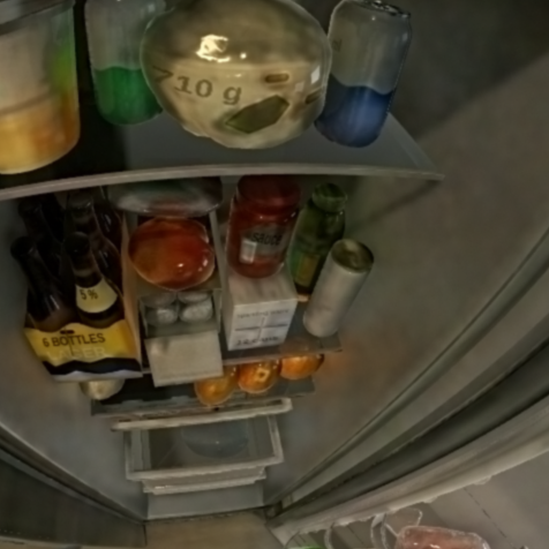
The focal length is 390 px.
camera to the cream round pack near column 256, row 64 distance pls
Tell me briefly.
Looks like 22.2 cm.
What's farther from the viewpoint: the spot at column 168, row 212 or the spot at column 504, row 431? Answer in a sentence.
The spot at column 168, row 212 is farther.
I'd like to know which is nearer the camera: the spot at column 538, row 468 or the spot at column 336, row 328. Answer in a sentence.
It's the spot at column 538, row 468.
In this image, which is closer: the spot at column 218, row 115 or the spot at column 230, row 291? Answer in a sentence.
That's the spot at column 218, row 115.
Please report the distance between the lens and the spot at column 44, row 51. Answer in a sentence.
The depth is 20.6 cm.
